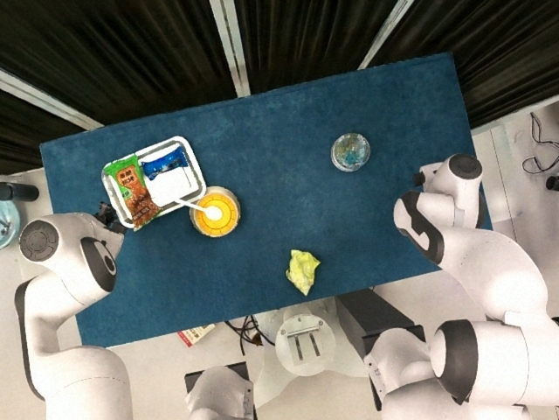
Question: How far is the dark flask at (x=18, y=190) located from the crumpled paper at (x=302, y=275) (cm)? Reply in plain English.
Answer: A straight line from the dark flask at (x=18, y=190) to the crumpled paper at (x=302, y=275) would be 126 cm long.

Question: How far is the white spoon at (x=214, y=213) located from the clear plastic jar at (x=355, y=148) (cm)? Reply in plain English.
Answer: A straight line from the white spoon at (x=214, y=213) to the clear plastic jar at (x=355, y=148) would be 42 cm long.

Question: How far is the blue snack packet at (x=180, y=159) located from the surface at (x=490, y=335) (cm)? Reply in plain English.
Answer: A straight line from the blue snack packet at (x=180, y=159) to the surface at (x=490, y=335) would be 89 cm long.

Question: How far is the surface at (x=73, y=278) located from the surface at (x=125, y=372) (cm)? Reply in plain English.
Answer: A straight line from the surface at (x=73, y=278) to the surface at (x=125, y=372) would be 21 cm long.

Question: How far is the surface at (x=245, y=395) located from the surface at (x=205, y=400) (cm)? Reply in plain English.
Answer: A straight line from the surface at (x=245, y=395) to the surface at (x=205, y=400) would be 20 cm long.

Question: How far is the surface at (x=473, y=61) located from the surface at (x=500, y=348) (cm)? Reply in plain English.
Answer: A straight line from the surface at (x=473, y=61) to the surface at (x=500, y=348) would be 95 cm long.

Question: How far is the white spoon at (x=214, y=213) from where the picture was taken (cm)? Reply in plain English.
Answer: In camera coordinates, the white spoon at (x=214, y=213) has a depth of 122 cm.

